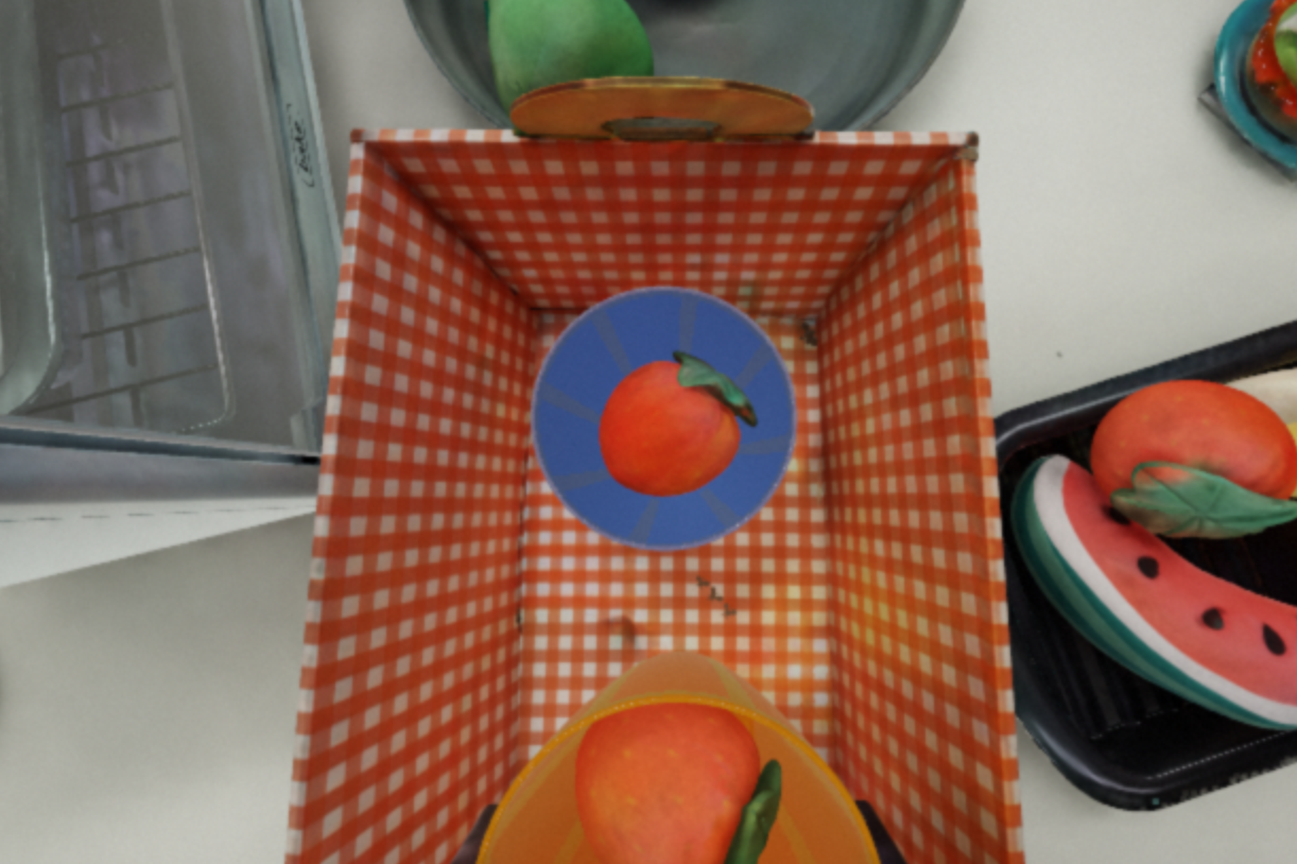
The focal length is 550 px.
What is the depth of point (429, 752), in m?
0.17
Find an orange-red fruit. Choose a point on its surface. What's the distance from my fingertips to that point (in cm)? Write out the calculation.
Where the fingertips would meet: pixel (677, 825), depth ~ 13.4 cm
Orange-red fruit: pixel (684, 429), depth ~ 18.1 cm
Forward = object depth - fingertip depth = 18.1 - 13.4 = 4.7 cm
Right of the fingertips ~ 0.2 cm
Down from the fingertips ~ -9.6 cm
Distance = sqrt(forward**2 + right**2 + down**2) = sqrt(4.7**2 + 0.2**2 + (-9.6)**2) = 10.7 cm
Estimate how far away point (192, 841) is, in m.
0.23
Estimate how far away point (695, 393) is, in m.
0.19
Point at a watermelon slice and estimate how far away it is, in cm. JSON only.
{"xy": [1223, 654], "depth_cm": 18.7}
